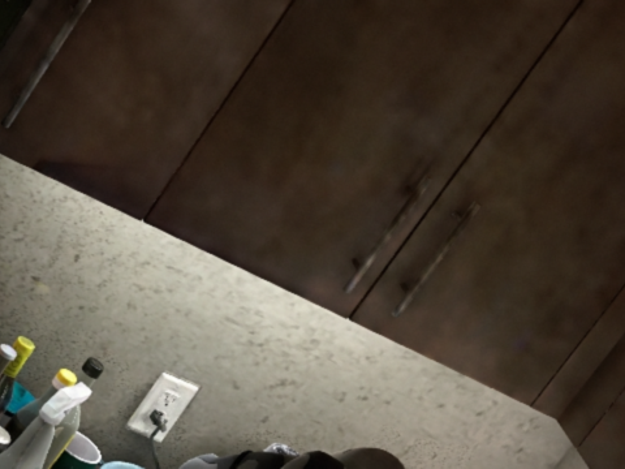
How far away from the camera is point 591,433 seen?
9.696 ft

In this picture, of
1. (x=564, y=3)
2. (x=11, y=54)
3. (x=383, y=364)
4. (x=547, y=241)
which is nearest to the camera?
(x=11, y=54)

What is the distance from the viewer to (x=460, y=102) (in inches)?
106.46

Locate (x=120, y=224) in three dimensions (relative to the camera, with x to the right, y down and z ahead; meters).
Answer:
(-0.295, -0.015, 2.994)

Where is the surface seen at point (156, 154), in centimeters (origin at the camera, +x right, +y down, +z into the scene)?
(-20.9, -10.7, 261.1)

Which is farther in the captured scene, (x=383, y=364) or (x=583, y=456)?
(x=383, y=364)

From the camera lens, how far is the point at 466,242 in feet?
9.263

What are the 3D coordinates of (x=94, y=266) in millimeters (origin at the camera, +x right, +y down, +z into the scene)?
(-338, 49, 3018)

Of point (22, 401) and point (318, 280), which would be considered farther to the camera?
point (22, 401)

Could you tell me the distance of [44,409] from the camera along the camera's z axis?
280.6 cm

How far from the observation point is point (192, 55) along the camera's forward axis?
100.55 inches

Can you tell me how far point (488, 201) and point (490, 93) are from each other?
17.3cm

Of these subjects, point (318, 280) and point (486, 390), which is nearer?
point (318, 280)

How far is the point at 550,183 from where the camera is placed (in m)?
2.813

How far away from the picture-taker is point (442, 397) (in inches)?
131.06

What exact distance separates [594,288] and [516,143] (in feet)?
0.983

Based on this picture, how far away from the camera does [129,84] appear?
254.9cm

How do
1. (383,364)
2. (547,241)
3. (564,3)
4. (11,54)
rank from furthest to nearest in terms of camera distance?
(383,364) > (547,241) > (564,3) > (11,54)

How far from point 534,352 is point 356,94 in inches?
21.82

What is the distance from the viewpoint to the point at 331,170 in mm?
2700

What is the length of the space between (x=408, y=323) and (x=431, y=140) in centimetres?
30.1

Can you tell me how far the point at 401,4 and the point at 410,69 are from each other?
0.325ft

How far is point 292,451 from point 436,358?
40.0 centimetres
